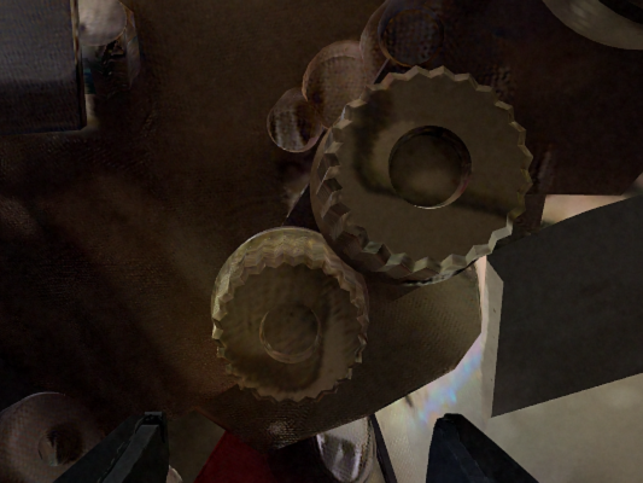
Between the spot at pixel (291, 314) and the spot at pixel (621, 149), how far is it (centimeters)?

6.0 cm.

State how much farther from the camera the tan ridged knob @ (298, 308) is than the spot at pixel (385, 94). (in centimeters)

2.7 cm.

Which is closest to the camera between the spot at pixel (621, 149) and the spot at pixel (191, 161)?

The spot at pixel (621, 149).

